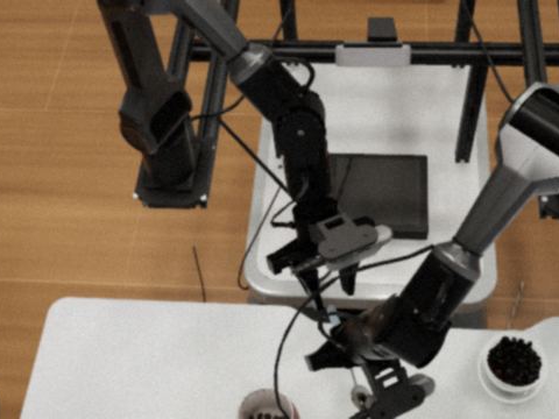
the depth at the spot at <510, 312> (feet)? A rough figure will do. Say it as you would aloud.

Seven feet

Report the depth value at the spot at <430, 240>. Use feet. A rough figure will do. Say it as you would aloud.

Five feet

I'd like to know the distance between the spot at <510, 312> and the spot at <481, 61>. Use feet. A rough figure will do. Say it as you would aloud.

Three feet

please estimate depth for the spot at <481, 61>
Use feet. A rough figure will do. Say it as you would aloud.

Five feet

